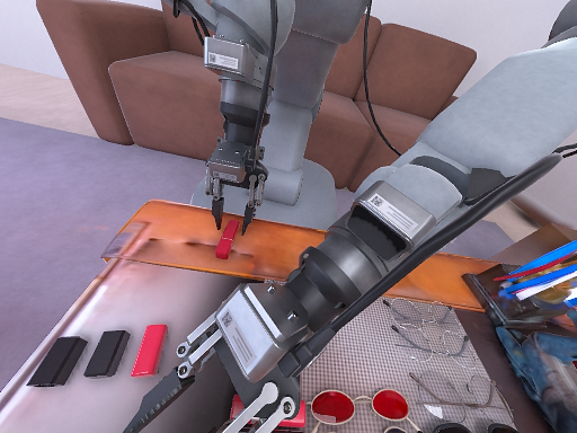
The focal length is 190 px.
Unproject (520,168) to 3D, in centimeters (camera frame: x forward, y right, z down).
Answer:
(16.8, 20.1, -4.2)

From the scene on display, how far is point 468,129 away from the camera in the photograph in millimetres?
187

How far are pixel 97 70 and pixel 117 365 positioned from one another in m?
1.29

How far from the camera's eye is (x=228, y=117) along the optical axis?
0.25m

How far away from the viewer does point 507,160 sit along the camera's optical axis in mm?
170

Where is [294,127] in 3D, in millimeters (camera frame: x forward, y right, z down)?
(684, 22, -313)

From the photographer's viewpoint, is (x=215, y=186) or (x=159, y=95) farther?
(x=159, y=95)

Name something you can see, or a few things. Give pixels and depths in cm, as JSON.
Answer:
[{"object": "clear glasses", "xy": [495, 408], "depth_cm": 24.4}, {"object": "red oval sunglasses", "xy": [342, 403], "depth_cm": 22.0}]

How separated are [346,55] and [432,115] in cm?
81.8

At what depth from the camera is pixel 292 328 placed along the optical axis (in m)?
0.10

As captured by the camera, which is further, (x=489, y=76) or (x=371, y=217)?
(x=489, y=76)

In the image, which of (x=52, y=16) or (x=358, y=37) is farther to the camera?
(x=358, y=37)

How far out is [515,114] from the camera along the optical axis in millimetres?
179

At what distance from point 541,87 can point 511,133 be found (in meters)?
0.06

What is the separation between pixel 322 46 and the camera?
0.40 meters

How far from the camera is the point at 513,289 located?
31.4cm

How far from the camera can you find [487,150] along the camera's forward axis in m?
0.18

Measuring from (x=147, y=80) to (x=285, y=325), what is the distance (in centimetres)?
125.9
